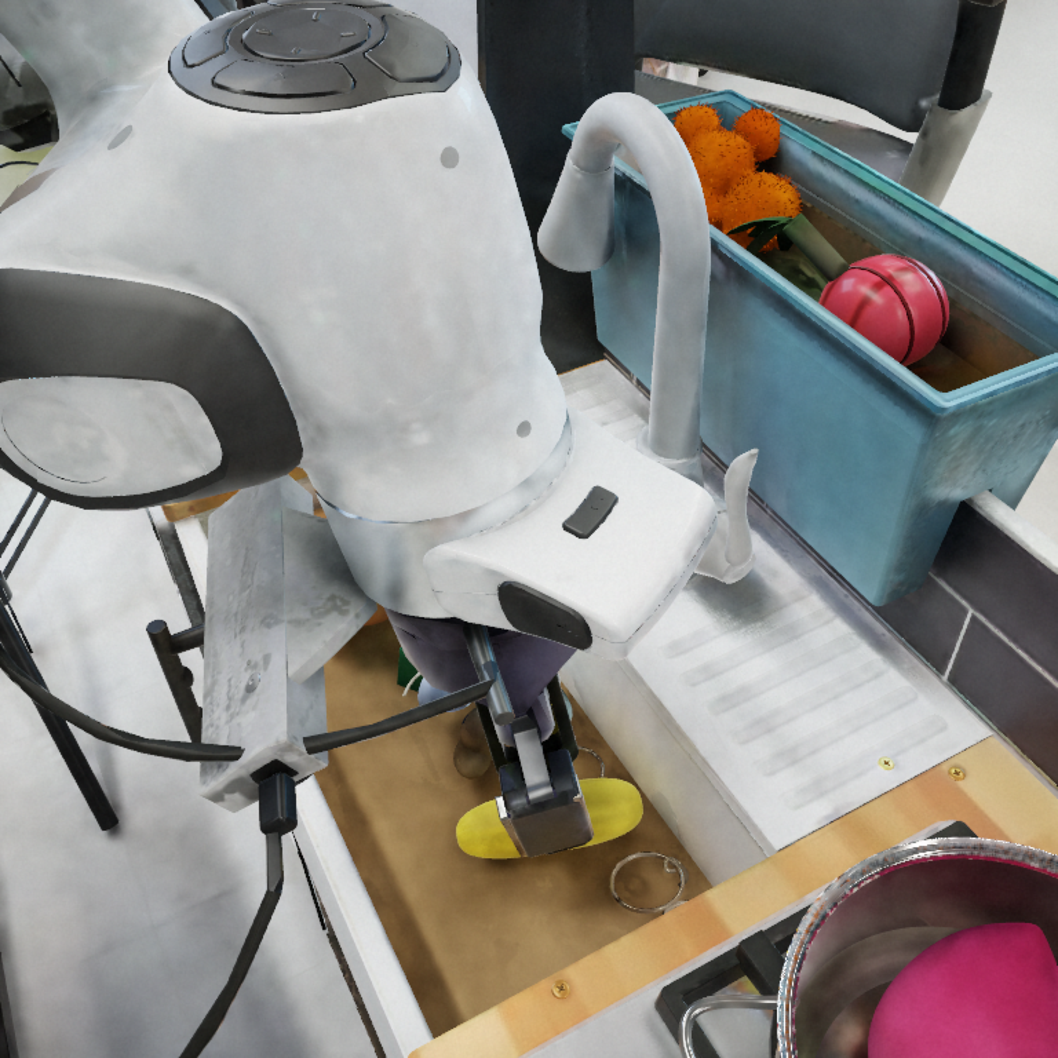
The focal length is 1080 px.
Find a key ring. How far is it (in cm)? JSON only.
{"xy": [678, 864], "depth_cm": 52.6}
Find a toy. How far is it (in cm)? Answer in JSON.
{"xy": [903, 305], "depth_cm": 42.7}
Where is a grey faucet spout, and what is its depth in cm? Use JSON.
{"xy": [685, 263], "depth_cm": 42.5}
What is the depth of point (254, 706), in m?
0.350
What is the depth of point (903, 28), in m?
1.072
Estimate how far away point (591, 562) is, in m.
0.329
